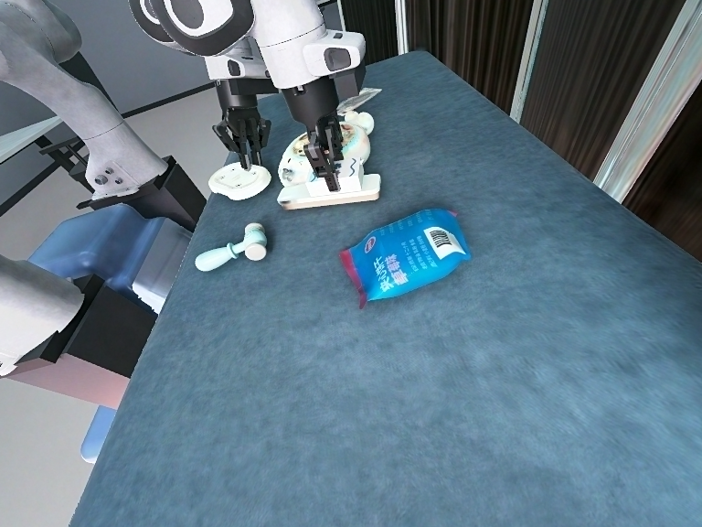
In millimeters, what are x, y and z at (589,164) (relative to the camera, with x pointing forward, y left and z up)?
(502, -434, 181)

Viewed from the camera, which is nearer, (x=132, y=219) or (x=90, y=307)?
(x=90, y=307)

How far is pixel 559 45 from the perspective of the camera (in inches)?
23.15

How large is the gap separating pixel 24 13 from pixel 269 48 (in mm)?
643

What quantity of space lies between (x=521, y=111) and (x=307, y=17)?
0.760m

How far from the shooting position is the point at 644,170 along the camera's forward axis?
409 millimetres

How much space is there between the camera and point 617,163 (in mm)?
424

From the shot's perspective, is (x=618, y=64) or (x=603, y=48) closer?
(x=618, y=64)

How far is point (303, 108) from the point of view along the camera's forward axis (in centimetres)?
37.9

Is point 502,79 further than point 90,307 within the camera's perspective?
Yes

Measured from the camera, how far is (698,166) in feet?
1.203

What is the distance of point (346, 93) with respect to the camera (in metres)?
0.350

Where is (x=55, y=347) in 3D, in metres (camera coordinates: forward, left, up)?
(0.437, 0.470, -0.133)

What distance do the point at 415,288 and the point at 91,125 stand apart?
0.855 metres

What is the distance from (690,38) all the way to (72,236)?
1095 mm

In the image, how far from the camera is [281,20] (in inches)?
12.07

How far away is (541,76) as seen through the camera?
0.678m
